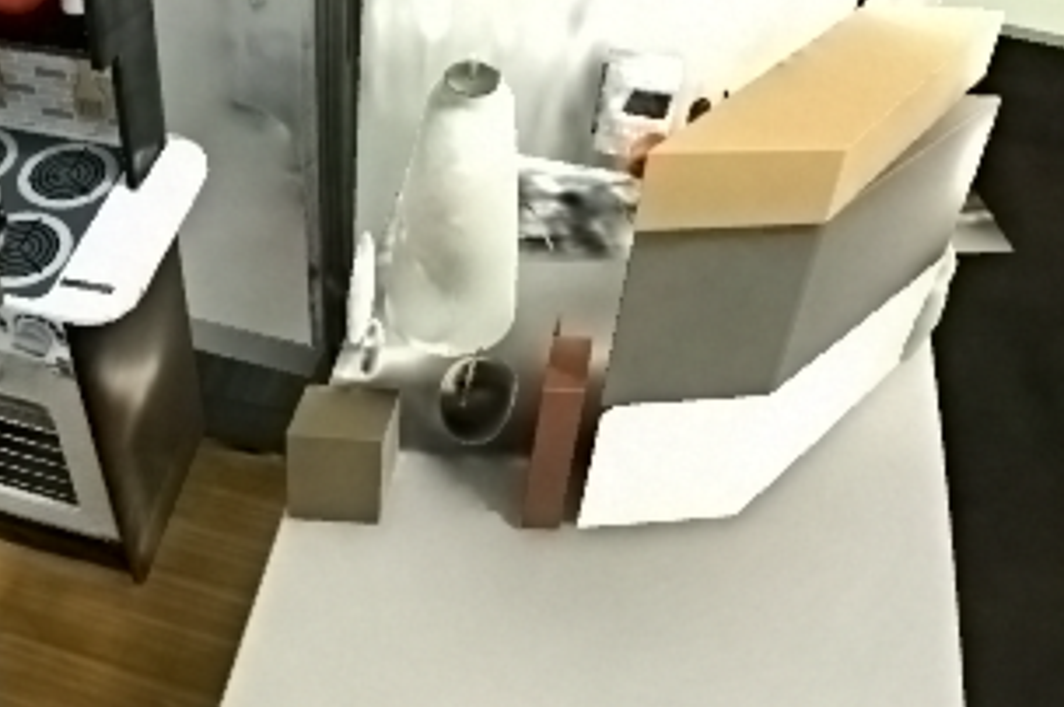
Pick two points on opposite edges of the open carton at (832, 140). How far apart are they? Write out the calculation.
Real size ≈ 8.4 cm
Opposite edges: (779, 63), (864, 187)
Size in pixels = sqrt((864 - 779)^2 + (187 - 63)^2) = 150 px
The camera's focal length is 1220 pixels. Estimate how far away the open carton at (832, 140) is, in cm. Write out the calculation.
Depth = focal length * real size / size in pixels = 1220 * 8.4 / 150 = 68.3 cm
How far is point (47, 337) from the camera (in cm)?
117.5
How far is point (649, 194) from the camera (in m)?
0.62
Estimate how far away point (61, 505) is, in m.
1.40
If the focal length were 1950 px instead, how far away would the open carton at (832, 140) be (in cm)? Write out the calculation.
Depth = focal length * real size / size in pixels = 1950 * 8.4 / 150 = 109.2 cm
